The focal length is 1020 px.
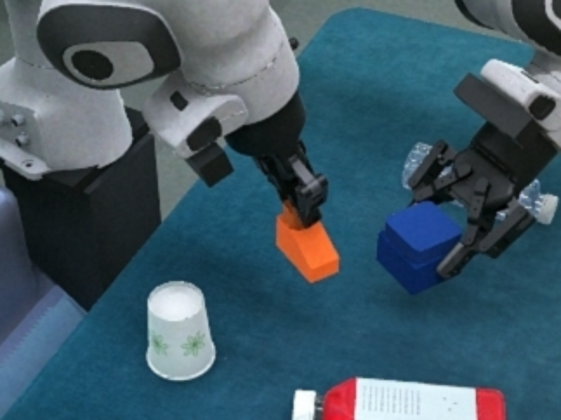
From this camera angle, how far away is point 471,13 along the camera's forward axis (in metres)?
1.042

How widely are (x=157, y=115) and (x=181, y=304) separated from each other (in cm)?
23.5

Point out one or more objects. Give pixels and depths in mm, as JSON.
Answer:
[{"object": "orange toy block", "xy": [320, 262], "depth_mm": 962}, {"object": "blue toy block", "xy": [405, 243], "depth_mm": 999}, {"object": "red bottle", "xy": [384, 408], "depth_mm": 917}]

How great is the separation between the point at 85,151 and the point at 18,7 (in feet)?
0.651

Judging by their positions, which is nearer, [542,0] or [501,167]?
[542,0]

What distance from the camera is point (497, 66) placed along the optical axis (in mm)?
961

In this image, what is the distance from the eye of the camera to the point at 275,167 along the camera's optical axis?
89.2cm

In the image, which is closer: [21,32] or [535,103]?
[535,103]

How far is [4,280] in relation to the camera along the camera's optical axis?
4.007ft

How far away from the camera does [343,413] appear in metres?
0.916

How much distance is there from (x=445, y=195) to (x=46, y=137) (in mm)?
485

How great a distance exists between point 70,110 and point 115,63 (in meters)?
0.462

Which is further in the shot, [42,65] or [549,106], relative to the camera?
[42,65]

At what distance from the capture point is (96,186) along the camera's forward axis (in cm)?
124.9

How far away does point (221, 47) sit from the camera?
75.9 cm

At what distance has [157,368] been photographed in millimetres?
1017

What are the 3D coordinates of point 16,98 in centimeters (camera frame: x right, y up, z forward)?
(-31.6, 13.4, 121.8)

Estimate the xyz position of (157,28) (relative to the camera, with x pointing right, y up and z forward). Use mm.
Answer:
(-90, 132, 742)
